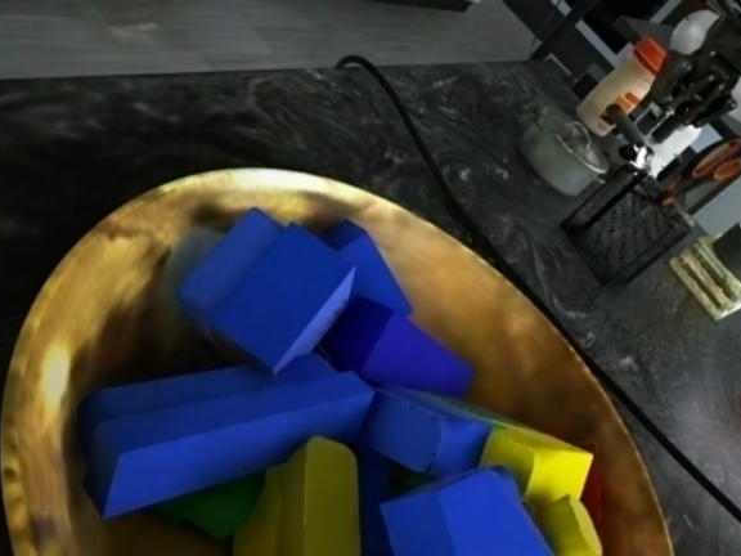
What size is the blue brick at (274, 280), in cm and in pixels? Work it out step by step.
Physical span ≈ 7.7 cm
Opposite edges: (218, 353), (311, 234)
Apparent span = √((311 − 218)² + (353 − 234)²) = 151 px
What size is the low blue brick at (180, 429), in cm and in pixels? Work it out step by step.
Physical span ≈ 12.7 cm
Opposite edges: (84, 459), (357, 375)
Apparent span = √((357 − 84)² + (459 − 375)²) = 286 px
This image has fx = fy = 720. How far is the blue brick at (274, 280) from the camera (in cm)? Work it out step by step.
Depth = focal length × physical span ÷ apparent span = 720 × 7.7 ÷ 151 = 36.7 cm
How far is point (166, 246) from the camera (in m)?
0.337
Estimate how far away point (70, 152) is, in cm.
43.3
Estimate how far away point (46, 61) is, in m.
1.976
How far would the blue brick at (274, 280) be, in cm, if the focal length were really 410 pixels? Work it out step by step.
Depth = focal length × physical span ÷ apparent span = 410 × 7.7 ÷ 151 = 20.9 cm
